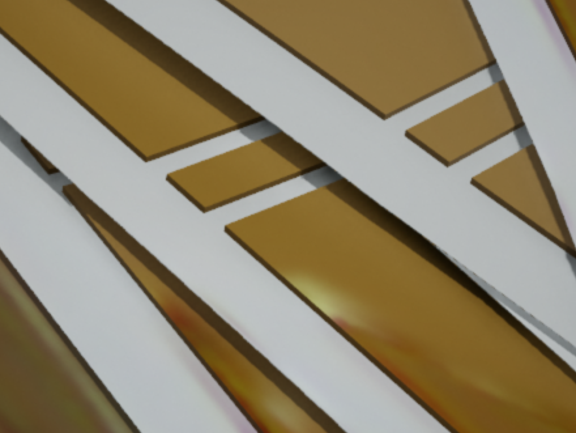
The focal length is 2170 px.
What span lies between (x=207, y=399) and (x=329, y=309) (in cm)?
2.8

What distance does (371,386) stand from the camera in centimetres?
36.8

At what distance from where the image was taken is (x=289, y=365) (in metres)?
0.37

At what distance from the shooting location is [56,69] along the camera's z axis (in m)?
0.42

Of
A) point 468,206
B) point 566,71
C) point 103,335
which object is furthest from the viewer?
point 566,71

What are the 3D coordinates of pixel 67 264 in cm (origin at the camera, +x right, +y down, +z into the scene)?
(-3.9, 0.9, 38.7)

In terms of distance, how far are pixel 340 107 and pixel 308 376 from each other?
0.07 m

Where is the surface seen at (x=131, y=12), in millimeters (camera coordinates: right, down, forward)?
(-31, -40, 427)

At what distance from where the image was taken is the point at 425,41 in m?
0.44

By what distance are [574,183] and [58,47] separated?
0.10m

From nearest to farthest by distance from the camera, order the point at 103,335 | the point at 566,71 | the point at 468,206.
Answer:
the point at 103,335, the point at 468,206, the point at 566,71

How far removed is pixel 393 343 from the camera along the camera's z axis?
375 mm

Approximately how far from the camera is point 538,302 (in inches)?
15.16

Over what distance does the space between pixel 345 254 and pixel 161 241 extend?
33mm

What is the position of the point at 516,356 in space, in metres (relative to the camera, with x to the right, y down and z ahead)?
(0.040, 0.024, 0.379)

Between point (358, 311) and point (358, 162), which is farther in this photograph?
point (358, 162)

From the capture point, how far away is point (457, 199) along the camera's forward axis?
0.40 m

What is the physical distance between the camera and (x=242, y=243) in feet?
1.28

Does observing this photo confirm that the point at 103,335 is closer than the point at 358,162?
Yes

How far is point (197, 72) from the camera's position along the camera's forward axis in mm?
427

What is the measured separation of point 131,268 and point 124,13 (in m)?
0.06

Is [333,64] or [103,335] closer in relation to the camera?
[103,335]

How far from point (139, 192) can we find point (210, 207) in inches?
0.53
